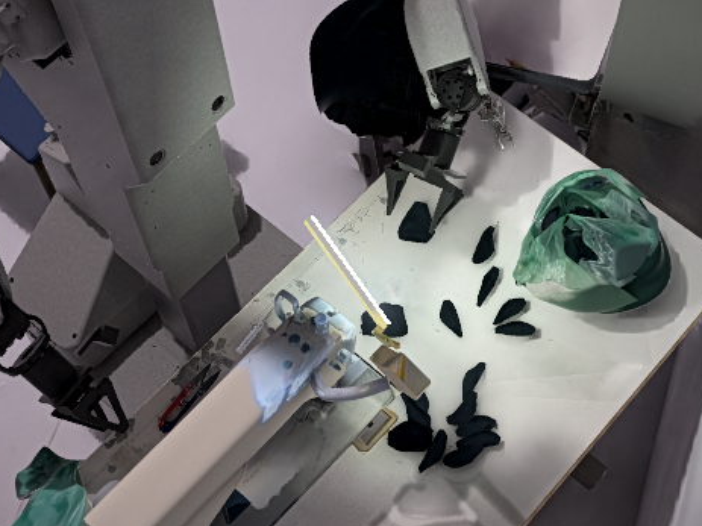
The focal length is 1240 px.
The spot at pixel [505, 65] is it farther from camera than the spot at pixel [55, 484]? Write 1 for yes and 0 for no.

1

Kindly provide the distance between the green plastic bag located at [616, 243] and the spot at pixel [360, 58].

3.2 feet

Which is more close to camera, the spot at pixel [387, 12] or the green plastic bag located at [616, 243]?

The green plastic bag located at [616, 243]

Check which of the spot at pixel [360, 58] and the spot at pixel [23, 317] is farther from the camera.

The spot at pixel [360, 58]

